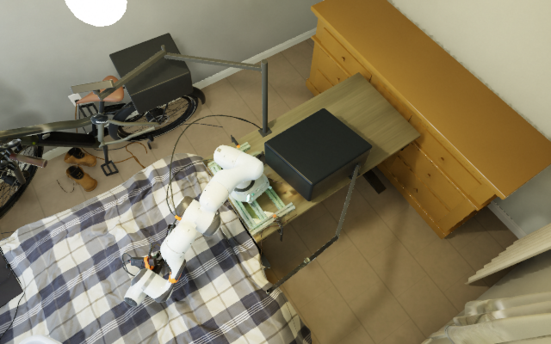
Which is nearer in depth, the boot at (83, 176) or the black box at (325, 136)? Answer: The black box.
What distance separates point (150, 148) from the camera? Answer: 3.09 m.
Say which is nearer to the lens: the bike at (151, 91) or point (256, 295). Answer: Point (256, 295).
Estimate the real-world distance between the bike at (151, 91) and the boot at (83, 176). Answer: 1.12 m.
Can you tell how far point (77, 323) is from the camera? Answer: 1.85 m.
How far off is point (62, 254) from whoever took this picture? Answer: 1.98 m.
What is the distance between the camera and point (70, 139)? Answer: 2.48 m.
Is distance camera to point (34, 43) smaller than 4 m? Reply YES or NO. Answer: YES.
